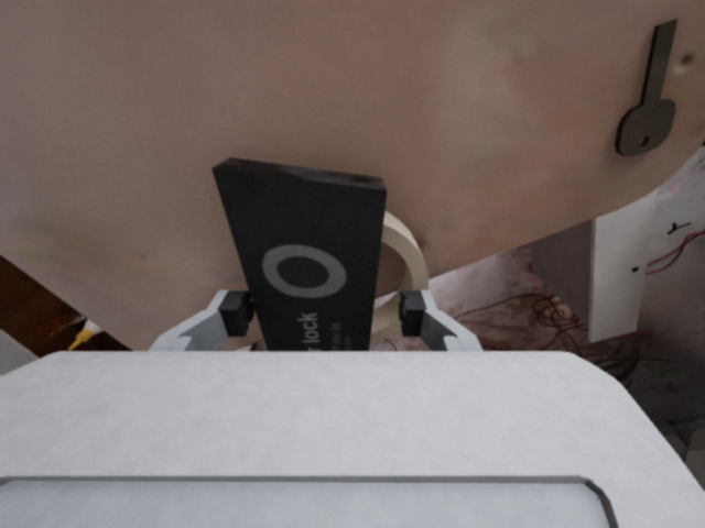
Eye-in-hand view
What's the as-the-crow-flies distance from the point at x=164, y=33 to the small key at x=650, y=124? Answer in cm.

around 22.5 cm

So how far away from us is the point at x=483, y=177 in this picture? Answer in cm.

around 15.0 cm

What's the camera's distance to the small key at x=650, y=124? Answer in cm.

around 13.5 cm

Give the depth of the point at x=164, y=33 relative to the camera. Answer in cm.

around 11.6 cm

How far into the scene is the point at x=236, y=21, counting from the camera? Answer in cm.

around 11.5 cm

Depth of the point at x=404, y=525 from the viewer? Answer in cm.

around 6.1 cm

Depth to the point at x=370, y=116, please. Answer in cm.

around 13.4 cm

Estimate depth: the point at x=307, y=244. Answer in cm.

around 12.3 cm

